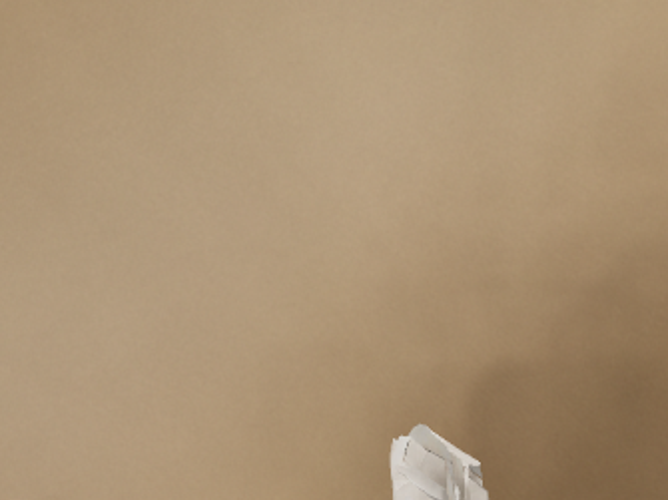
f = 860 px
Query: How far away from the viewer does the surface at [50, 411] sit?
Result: It's about 21.3 centimetres away.
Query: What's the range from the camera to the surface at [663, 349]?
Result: About 19.9 centimetres.
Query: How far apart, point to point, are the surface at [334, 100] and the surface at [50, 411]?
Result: Best guess: 9.7 centimetres.
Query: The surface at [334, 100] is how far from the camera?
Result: The surface at [334, 100] sits about 20.4 centimetres away.
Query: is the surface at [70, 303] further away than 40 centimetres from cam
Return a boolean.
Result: false
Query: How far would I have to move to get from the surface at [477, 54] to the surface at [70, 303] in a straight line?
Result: It's about 11.2 centimetres.
